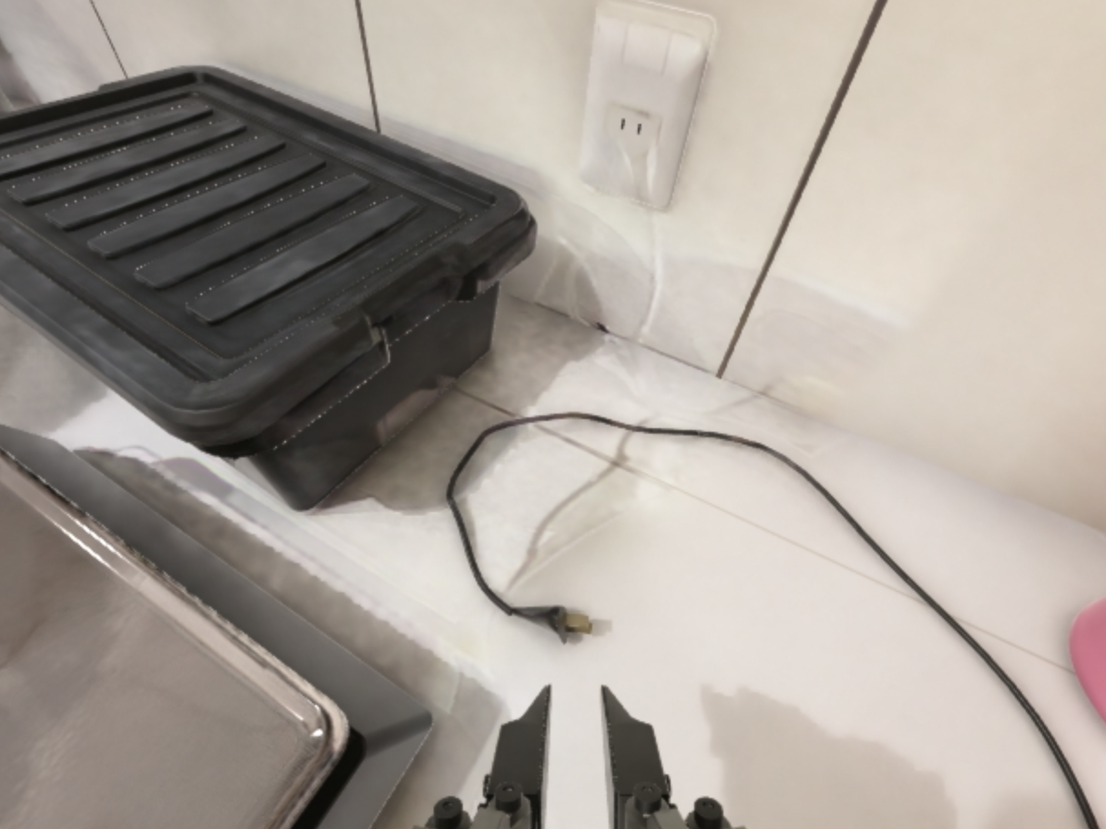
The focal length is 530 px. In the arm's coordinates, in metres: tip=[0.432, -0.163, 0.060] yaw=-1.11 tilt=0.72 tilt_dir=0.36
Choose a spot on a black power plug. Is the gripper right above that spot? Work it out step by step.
Black power plug: at (554, 624)
Where the gripper would land: (549, 756)
Error right in the image ≈ -0.002 m
Error up in the image ≈ 0.058 m
Image right, in the arm's axes = (cos(yaw), sin(yaw)) = (cos(-1.11), sin(-1.11)) = (0.445, -0.896)
Image up, in the arm's axes = (-sin(yaw), cos(yaw)) = (0.896, 0.445)
Move = error right × image right + error up × image up = -0.002 × (0.445, -0.896) + 0.058 × (0.896, 0.445) = (0.051, 0.028) m
Target = tip + move = (0.432, -0.163) + (0.051, 0.028) = (0.483, -0.135) m
Length of the move = √(0.051² + 0.028²) = 0.058 m
Lined up (within 0.02 m)? 0.058 ≥ 0.02, so no
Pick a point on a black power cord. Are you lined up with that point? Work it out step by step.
Black power cord: at (1070, 777)
Where the gripper would land: (549, 756)
Error right in the image ≈ 0.296 m
Error up in the image ≈ -0.007 m
Image right, in the arm's axes = (cos(yaw), sin(yaw)) = (cos(-1.11), sin(-1.11)) = (0.445, -0.896)
Image up, in the arm's axes = (-sin(yaw), cos(yaw)) = (0.896, 0.445)
Move = error right × image right + error up × image up = 0.296 × (0.445, -0.896) + (-0.007) × (0.896, 0.445) = (0.125, -0.268) m
Target = tip + move = (0.432, -0.163) + (0.125, -0.268) = (0.557, -0.431) m
Length of the move = √(0.125² + (-0.268)²) = 0.296 m
Lined up (within 0.02 m)? 0.296 ≥ 0.02, so no
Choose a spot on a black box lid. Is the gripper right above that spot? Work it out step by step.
Black box lid: at (283, 268)
Where the gripper would land: (549, 756)
Error right in the image ≈ -0.181 m
Error up in the image ≈ 0.224 m
Image right, in the arm's axes = (cos(yaw), sin(yaw)) = (cos(-1.11), sin(-1.11)) = (0.445, -0.896)
Image up, in the arm's axes = (-sin(yaw), cos(yaw)) = (0.896, 0.445)
Move = error right × image right + error up × image up = -0.181 × (0.445, -0.896) + 0.224 × (0.896, 0.445) = (0.120, 0.262) m
Target = tip + move = (0.432, -0.163) + (0.120, 0.262) = (0.552, 0.099) m
Length of the move = √(0.120² + 0.262²) = 0.288 m
Lined up (within 0.02 m)? 0.288 ≥ 0.02, so no
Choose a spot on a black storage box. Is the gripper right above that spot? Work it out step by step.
Black storage box: at (432, 354)
Where the gripper would land: (549, 756)
Error right in the image ≈ -0.101 m
Error up in the image ≈ 0.241 m
Image right, in the arm's axes = (cos(yaw), sin(yaw)) = (cos(-1.11), sin(-1.11)) = (0.445, -0.896)
Image up, in the arm's axes = (-sin(yaw), cos(yaw)) = (0.896, 0.445)
Move = error right × image right + error up × image up = -0.101 × (0.445, -0.896) + 0.241 × (0.896, 0.445) = (0.171, 0.198) m
Target = tip + move = (0.432, -0.163) + (0.171, 0.198) = (0.603, 0.035) m
Length of the move = √(0.171² + 0.198²) = 0.262 m
Lined up (within 0.02 m)? 0.262 ≥ 0.02, so no
